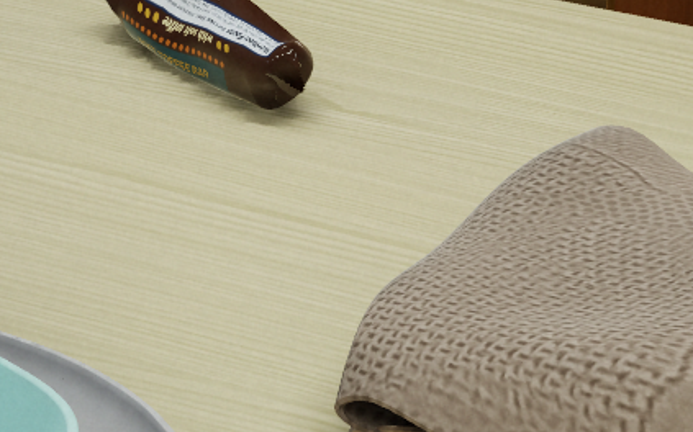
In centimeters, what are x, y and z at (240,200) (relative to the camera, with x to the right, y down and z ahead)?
(-3.4, -0.5, 115.7)

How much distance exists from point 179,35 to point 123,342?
0.258m

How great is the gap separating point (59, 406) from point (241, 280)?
19.6 cm

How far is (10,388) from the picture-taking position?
920 millimetres

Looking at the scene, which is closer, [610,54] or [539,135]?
[539,135]

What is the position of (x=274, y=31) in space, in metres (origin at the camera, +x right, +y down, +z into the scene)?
(-0.025, -0.063, 1.247)

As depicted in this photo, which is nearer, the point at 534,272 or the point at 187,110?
the point at 534,272

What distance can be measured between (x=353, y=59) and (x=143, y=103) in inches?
3.76

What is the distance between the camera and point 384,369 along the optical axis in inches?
37.78

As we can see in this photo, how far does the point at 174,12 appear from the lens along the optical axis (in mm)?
1285

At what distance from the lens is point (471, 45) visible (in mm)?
1330

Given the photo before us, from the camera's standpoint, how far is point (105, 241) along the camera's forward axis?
1.116 metres

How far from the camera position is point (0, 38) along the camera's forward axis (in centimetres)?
131.0

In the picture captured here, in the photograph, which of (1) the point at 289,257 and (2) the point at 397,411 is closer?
(2) the point at 397,411

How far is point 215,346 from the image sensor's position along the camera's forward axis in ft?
3.407

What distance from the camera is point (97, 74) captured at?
127.5 centimetres
